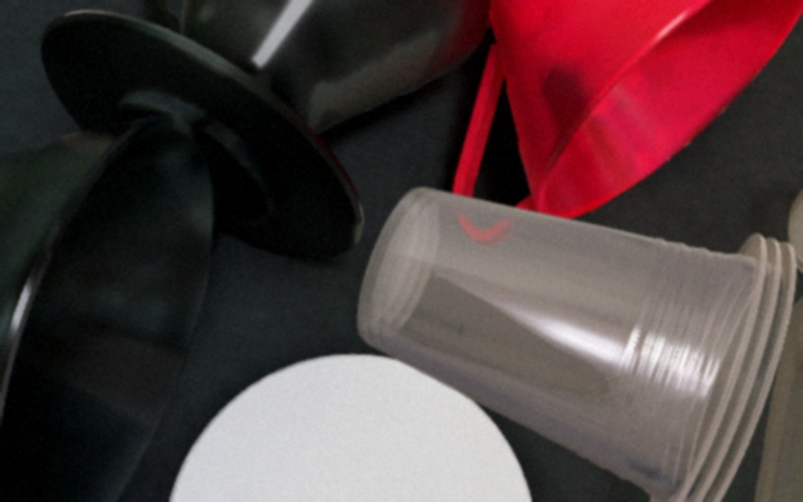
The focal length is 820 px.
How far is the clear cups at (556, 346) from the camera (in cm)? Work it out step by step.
Physical span ≈ 9.0 cm
Opposite edges: (357, 318), (773, 377)
Apparent span = √((773 - 357)² + (377 - 318)²) = 420 px
Depth = focal length · physical span / apparent span = 820 · 9.0 / 420 = 17.6 cm
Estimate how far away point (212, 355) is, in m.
0.214
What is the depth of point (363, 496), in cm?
18.8
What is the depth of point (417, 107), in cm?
25.6
